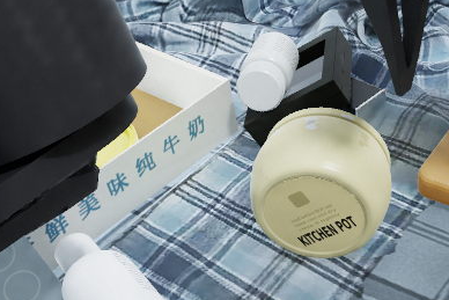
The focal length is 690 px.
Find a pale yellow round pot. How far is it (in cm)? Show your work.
Pixel: (339, 187)
Opposite edges: (320, 107), (320, 258)
Apparent size = 258 - 107 = 151 px
Physical size ≈ 8.0 cm
Distance from the camera = focal length × physical size / apparent size = 690 × 8.0 / 151 = 36.6 cm
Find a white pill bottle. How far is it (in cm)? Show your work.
Pixel: (280, 52)
Opposite edges: (244, 60), (290, 83)
Apparent size = √((290 - 244)² + (83 - 60)²) = 51 px
Physical size ≈ 3.2 cm
Distance from the camera = focal length × physical size / apparent size = 690 × 3.2 / 51 = 43.3 cm
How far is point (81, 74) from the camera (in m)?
0.141
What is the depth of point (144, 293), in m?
0.326
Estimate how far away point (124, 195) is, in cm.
41.6
